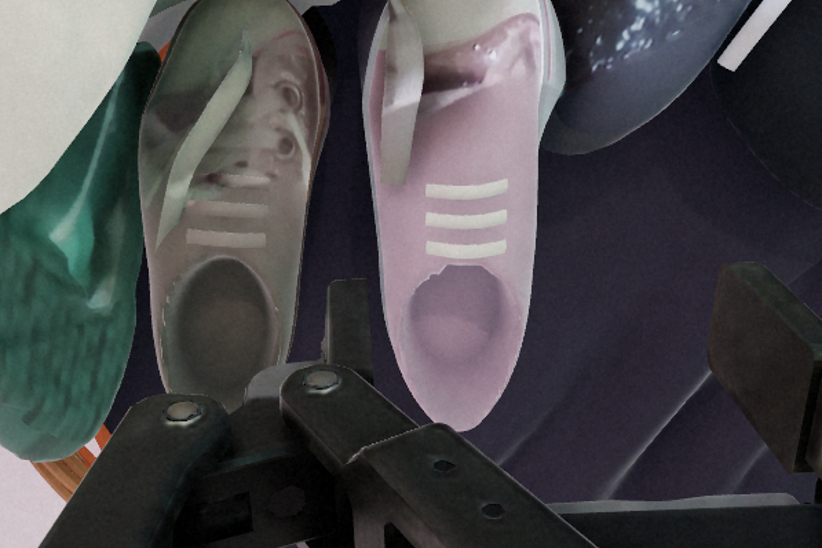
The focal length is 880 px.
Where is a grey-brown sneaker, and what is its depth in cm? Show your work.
Position in the image: (256, 141)
Edges: (139, 181), (308, 209)
Span in the image = √((308 − 139)² + (209 − 181)²) = 171 px
Actual span ≈ 5.0 cm
Distance from the camera = focal length × actual span ÷ span in the image = 880 × 5.0 ÷ 171 = 25.7 cm
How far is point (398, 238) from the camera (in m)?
0.244
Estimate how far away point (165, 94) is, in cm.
26.0
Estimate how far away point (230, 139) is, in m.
0.250
